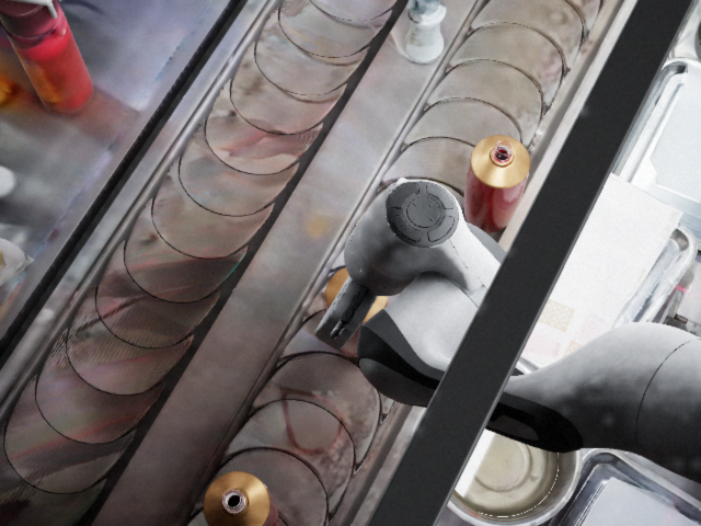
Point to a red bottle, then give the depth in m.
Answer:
(491,193), 1.401 m

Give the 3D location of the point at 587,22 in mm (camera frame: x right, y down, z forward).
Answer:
(373, -378, 1672)

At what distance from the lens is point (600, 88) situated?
79.7 cm

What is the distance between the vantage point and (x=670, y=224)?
1.489 m

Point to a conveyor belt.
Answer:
(261, 141)

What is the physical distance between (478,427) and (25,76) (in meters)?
1.214

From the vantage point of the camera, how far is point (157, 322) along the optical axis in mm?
1507

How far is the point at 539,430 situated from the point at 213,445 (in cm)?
63.6

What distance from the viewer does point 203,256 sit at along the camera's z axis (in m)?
1.542

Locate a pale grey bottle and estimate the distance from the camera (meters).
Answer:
(426, 49), 1.614 meters

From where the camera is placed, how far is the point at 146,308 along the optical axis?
1.515m

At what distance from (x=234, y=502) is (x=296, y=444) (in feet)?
0.549

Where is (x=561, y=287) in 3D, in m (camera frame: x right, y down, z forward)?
(0.295, 0.034, 1.487)

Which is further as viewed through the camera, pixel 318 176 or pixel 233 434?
pixel 318 176

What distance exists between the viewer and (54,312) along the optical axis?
59.24 inches

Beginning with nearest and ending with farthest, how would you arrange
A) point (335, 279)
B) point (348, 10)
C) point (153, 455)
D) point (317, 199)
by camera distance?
point (335, 279) < point (153, 455) < point (317, 199) < point (348, 10)

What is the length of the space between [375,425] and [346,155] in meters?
0.408

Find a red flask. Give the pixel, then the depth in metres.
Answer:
(38,54), 1.489 metres

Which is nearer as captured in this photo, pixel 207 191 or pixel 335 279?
pixel 335 279

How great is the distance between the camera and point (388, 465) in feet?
4.637

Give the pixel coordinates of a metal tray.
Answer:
(654,285)

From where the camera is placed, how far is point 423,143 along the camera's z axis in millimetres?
1602
